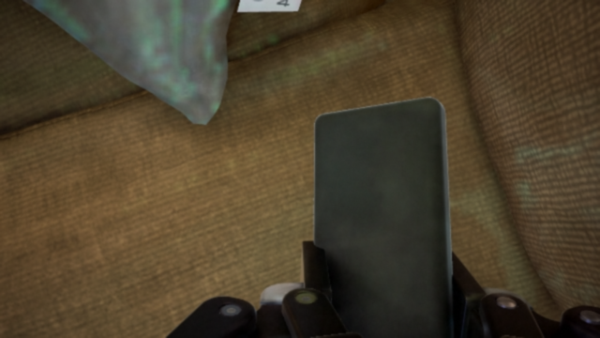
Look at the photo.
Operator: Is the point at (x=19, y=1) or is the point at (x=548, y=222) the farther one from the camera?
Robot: The point at (x=19, y=1).
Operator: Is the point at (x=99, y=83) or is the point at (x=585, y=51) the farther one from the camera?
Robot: The point at (x=99, y=83).
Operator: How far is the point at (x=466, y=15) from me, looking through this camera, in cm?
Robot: Approx. 29.3 centimeters.
